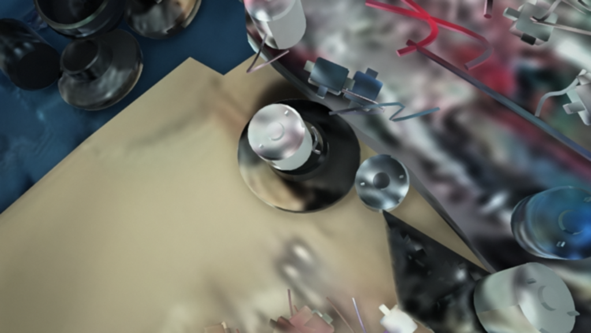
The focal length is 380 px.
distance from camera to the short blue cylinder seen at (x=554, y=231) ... 128 mm.
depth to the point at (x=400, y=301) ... 155 mm.
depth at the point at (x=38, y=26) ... 267 mm.
